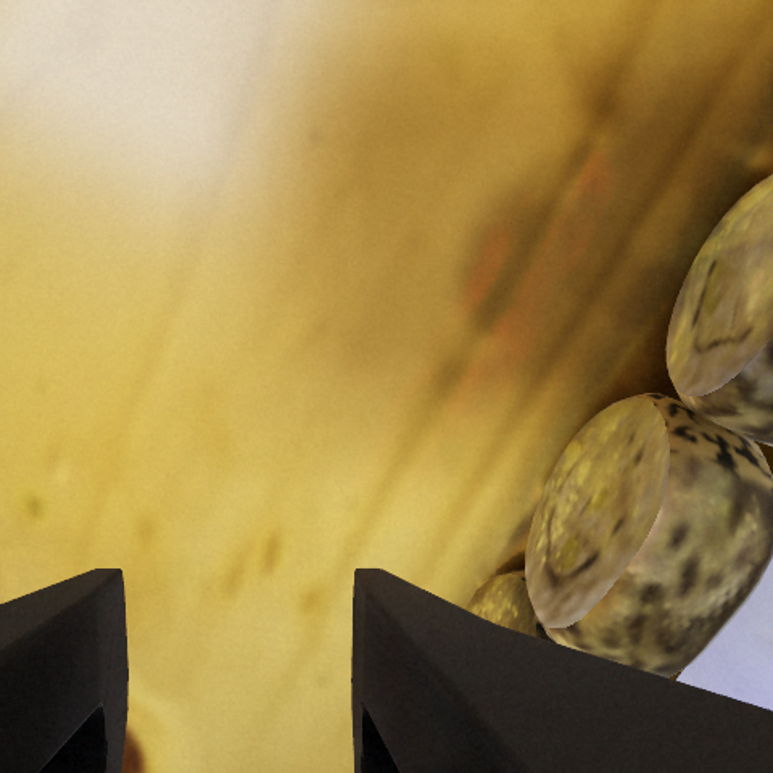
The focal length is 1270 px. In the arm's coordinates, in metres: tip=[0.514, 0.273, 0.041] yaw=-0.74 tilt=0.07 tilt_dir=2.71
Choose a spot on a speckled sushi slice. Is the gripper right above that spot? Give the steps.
Speckled sushi slice: at (772, 316)
Going straight down, the gripper lands at: (304, 293)
Offset right in the image ≈ 0.070 m
Offset up in the image ≈ 0.008 m
Image right, in the arm's axes = (cos(yaw), sin(yaw)) = (cos(-0.74), sin(-0.74)) = (0.738, -0.674)
Image up, in the arm's axes = (-sin(yaw), cos(yaw)) = (0.674, 0.738)
Move = offset right * image right + offset up * image up = 0.070 * (0.738, -0.674) + 0.008 * (0.674, 0.738) = (0.057, -0.041) m
Target = tip + move = (0.514, 0.273) + (0.057, -0.041) = (0.571, 0.232) m
Distance to move = sqrt(0.057^2 + (-0.041)^2) = 0.070 m
Lined up (within 0.02 m)? 0.070 >= 0.02, so no
